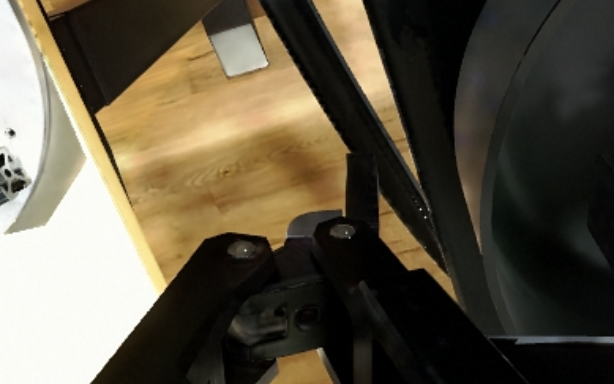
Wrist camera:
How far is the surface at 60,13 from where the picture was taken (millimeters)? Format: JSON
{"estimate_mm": 505}

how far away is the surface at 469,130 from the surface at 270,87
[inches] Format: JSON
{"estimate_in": 40.6}

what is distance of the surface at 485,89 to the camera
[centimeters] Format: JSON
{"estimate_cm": 17.3}

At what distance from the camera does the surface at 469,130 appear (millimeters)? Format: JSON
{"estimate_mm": 187}

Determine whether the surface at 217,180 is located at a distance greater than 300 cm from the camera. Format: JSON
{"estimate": false}

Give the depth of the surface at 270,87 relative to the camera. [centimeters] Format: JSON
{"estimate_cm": 119.7}

